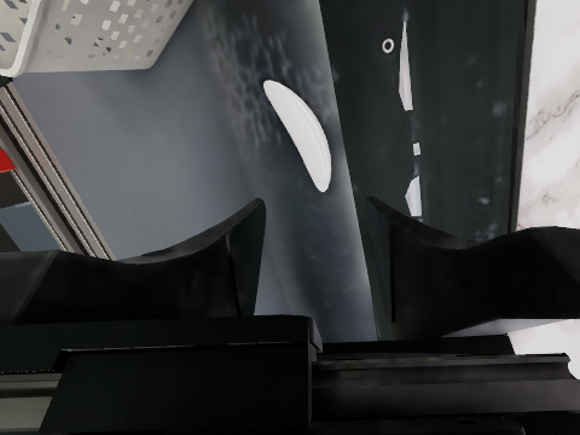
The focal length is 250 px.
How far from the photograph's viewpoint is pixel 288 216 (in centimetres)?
28.8

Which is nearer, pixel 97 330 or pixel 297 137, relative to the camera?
pixel 97 330

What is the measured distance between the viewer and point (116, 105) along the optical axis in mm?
319

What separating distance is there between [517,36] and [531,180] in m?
0.11

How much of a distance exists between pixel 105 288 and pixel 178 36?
28.6 centimetres

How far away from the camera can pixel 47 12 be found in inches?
6.87

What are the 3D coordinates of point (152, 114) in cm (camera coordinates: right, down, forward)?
(-15.0, -11.6, 30.4)

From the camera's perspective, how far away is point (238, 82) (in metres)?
0.25

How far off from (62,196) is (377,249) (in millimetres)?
497

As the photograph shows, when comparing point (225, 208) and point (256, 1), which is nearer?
point (256, 1)

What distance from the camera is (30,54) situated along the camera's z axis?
0.629 feet

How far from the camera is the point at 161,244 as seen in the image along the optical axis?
39.2 centimetres

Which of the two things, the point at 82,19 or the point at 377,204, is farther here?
the point at 82,19

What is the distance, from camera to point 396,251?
0.324 feet

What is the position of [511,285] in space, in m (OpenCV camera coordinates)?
(0.039, 0.012, 0.039)

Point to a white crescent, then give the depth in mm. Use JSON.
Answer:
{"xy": [284, 105], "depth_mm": 227}

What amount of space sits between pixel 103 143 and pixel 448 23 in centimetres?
39.9

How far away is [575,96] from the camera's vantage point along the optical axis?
152 millimetres
